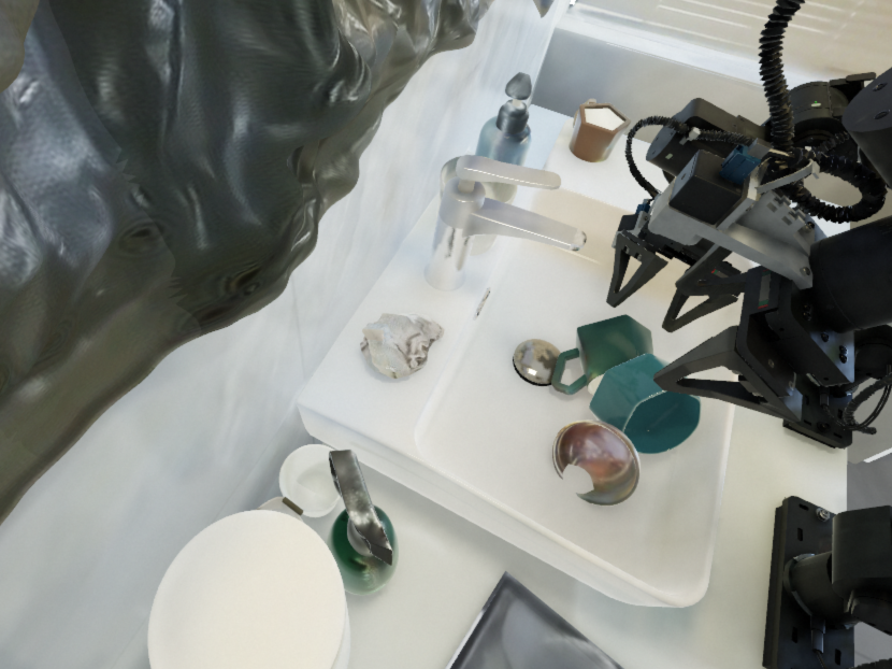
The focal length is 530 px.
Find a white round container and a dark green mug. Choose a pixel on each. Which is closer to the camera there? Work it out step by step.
White round container: at (284, 664), depth ≈ 33.8 cm
Dark green mug: at (601, 338), depth ≈ 64.8 cm
Comparison: 33.8 < 64.8
Closer: white round container
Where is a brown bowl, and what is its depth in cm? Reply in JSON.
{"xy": [606, 457], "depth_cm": 60.9}
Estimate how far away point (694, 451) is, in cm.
59.6
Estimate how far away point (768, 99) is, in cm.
27.1
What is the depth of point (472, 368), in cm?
69.2
